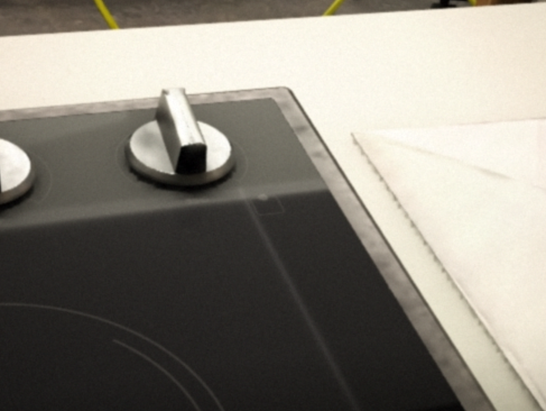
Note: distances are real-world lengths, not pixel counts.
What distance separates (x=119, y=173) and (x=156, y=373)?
10.6 centimetres

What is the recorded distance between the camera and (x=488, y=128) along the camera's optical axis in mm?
549

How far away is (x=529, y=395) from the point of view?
0.42 metres

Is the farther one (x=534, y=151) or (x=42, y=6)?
(x=42, y=6)

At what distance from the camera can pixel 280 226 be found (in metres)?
0.47

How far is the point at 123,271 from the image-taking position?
17.30 inches

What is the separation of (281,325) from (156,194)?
0.262 ft

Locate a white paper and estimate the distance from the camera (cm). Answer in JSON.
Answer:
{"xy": [497, 241], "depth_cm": 47.7}

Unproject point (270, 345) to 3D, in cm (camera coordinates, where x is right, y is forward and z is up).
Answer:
(-0.1, 41.8, -4.4)

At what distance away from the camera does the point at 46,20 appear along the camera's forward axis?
2.37 metres

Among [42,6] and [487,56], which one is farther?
[42,6]

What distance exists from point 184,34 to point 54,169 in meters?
0.13

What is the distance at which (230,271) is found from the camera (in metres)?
0.45

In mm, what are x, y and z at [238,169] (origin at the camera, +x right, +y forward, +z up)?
(-13, 495, 14)

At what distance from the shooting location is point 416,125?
1.798 ft

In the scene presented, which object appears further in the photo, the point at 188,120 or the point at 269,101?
the point at 269,101

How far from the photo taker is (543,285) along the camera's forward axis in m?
0.46

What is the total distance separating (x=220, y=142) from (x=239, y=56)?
89 mm
